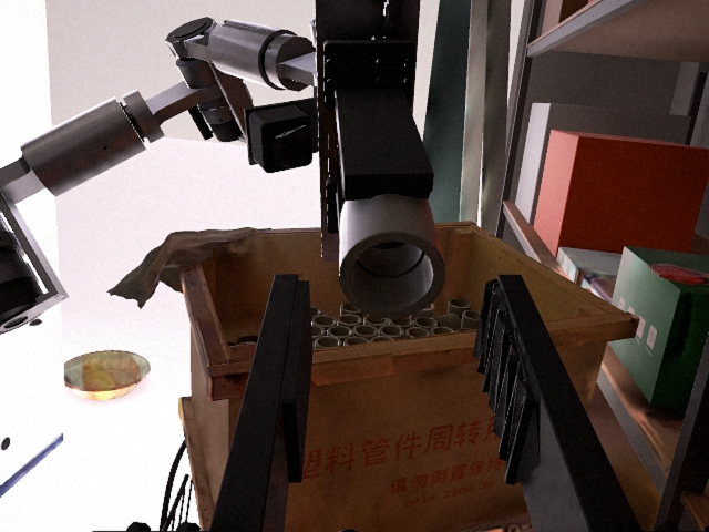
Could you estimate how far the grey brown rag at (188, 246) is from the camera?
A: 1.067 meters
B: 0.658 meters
B: 0.658 meters
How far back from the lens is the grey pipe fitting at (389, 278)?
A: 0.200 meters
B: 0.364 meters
A: 0.200 meters
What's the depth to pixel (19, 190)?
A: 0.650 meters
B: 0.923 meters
A: 0.650 meters
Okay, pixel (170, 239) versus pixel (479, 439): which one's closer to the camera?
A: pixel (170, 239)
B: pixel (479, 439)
B: pixel (479, 439)
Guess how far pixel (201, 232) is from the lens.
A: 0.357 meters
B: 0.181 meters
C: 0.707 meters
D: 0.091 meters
C: 0.707 meters
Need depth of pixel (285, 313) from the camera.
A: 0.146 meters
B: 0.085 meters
A: 0.146 meters
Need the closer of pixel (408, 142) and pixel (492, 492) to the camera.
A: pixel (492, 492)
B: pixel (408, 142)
B: pixel (408, 142)
